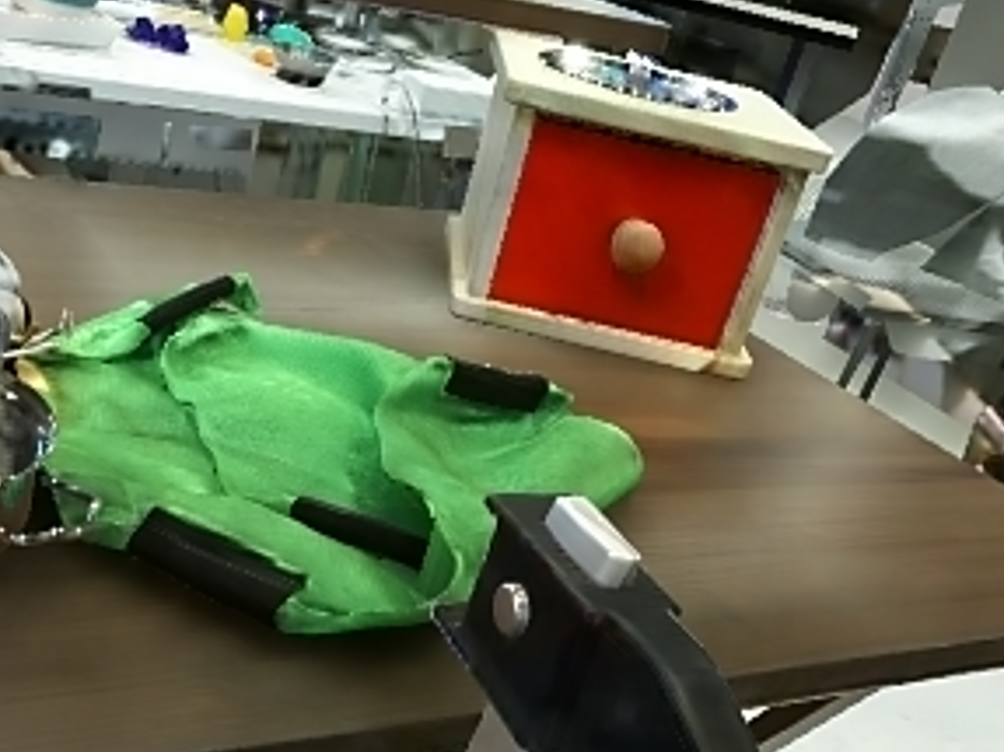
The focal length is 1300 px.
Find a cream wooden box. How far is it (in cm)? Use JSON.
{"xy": [645, 253], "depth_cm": 58.2}
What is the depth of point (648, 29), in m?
0.723
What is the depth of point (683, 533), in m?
0.465
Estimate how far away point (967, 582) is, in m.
0.481
